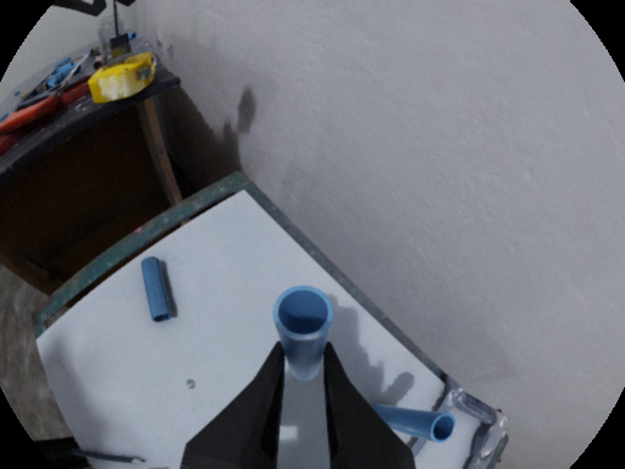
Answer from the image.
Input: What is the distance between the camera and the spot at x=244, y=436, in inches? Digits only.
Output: 2.0
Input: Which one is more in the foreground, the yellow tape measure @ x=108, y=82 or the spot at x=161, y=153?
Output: yellow tape measure @ x=108, y=82
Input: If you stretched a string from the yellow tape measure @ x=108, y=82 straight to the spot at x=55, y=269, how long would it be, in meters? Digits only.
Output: 0.591
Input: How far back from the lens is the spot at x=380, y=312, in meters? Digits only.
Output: 0.275
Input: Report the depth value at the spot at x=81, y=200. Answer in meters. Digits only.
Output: 0.360
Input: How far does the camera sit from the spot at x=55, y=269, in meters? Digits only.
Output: 0.378
